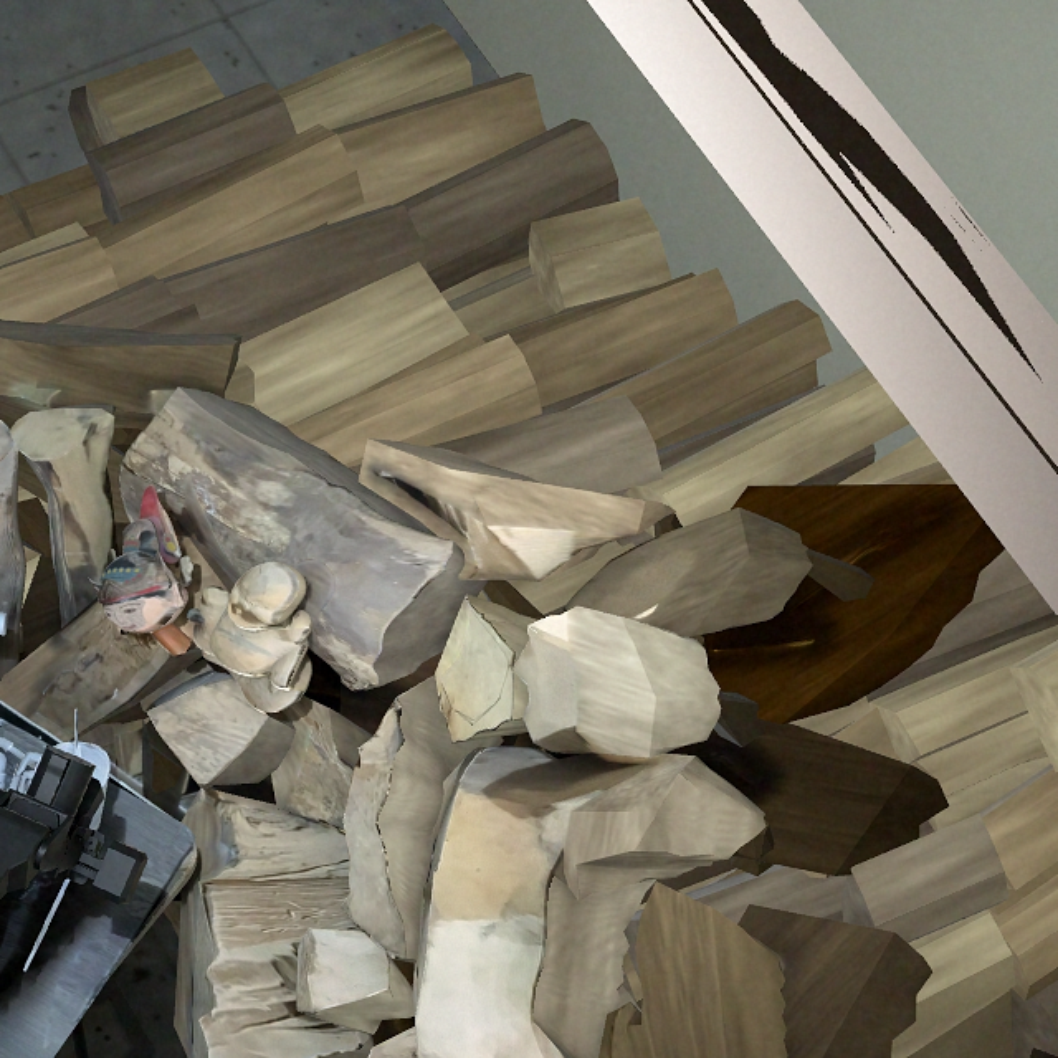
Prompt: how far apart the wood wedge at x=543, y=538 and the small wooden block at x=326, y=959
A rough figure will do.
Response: Approximately 0.5 metres.

